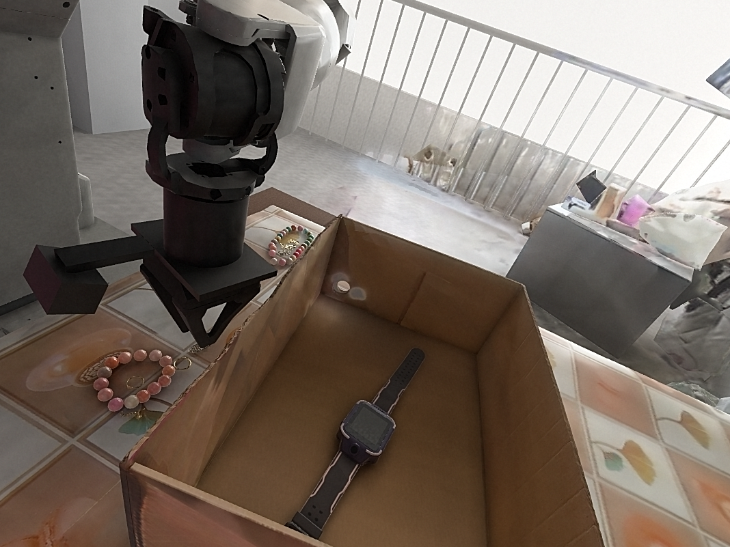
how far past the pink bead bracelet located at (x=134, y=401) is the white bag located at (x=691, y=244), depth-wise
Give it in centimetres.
Approx. 108.8 centimetres.

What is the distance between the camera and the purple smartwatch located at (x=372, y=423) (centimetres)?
Approx. 31.6 centimetres.

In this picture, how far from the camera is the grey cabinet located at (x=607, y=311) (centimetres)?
Approx. 147.9 centimetres.

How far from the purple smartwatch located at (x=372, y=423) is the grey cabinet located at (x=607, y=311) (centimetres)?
Approx. 153.9 centimetres.

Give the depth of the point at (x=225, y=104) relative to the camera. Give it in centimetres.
Approx. 20.8 centimetres.

